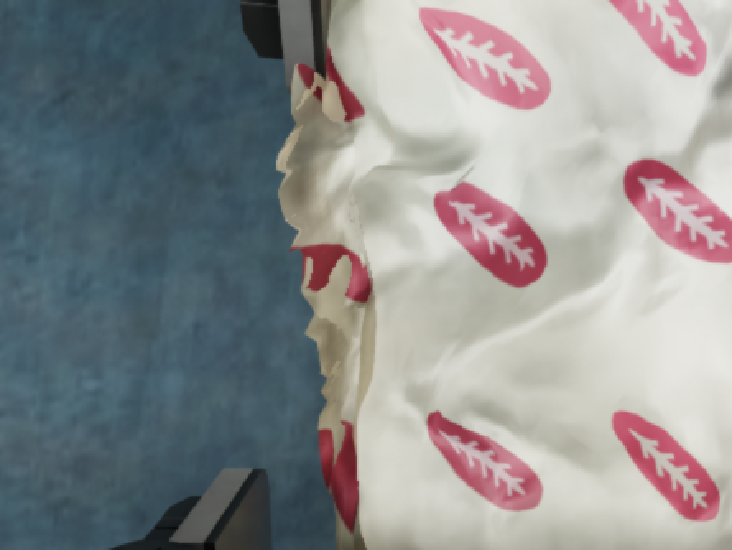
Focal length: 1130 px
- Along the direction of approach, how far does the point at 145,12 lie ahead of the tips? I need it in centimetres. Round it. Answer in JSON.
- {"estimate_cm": 13}
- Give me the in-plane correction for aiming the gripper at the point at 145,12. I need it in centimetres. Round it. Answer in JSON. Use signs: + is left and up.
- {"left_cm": 10, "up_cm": 9}
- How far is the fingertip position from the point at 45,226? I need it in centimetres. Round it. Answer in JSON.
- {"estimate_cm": 18}
